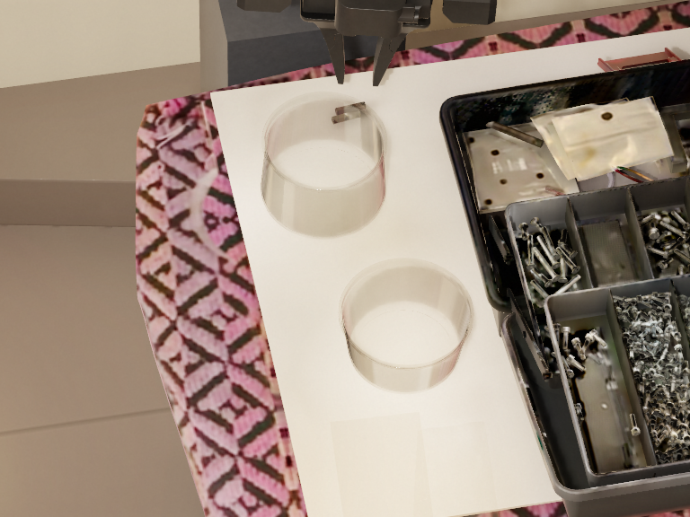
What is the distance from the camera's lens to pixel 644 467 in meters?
2.429

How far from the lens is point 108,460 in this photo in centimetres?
347.9

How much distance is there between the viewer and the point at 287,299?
264.7 cm

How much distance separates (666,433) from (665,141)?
0.291 m

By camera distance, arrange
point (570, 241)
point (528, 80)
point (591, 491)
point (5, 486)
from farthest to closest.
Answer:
point (5, 486)
point (528, 80)
point (570, 241)
point (591, 491)

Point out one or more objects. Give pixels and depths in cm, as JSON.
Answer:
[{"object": "clear empty tub", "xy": [413, 320], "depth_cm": 263.4}]

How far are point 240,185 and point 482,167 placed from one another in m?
0.182

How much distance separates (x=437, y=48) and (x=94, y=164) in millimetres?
857

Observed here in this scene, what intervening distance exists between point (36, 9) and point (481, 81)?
35.30 inches

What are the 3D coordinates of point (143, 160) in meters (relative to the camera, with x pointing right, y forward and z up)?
(-0.150, 2.730, 0.073)

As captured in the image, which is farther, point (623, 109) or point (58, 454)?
point (58, 454)

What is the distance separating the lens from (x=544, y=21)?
3714mm

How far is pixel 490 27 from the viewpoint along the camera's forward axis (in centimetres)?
370.8

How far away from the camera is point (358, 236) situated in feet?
8.797

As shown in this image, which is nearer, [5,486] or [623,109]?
[623,109]

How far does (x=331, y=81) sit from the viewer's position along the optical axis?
2.766 meters

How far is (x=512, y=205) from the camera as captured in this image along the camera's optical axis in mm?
2574

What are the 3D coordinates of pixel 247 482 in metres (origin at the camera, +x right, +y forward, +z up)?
(-0.068, 2.563, -0.156)
